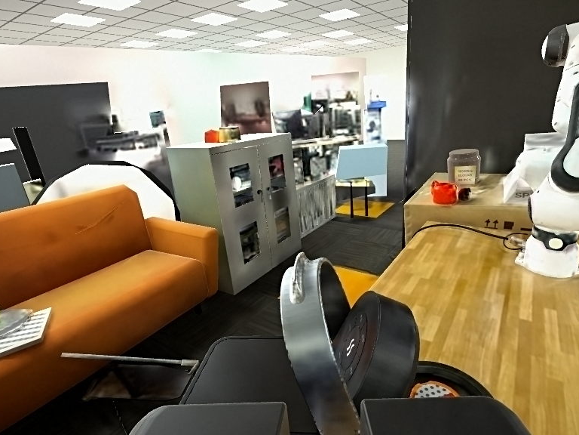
the striped rectangular slab seen at (x=7, y=343) → the surface at (x=313, y=405) length (mm) = 1712
the striped rectangular slab seen at (x=7, y=343) z-depth (mm) = 1434
range to the surface at (x=465, y=198) (mm) = 1444
camera depth of the surface at (x=553, y=143) (mm) = 1350
closer to viewer the surface at (x=105, y=370) vs the surface at (x=324, y=433) = surface at (x=324, y=433)
estimated depth of the surface at (x=434, y=325) (mm) = 799
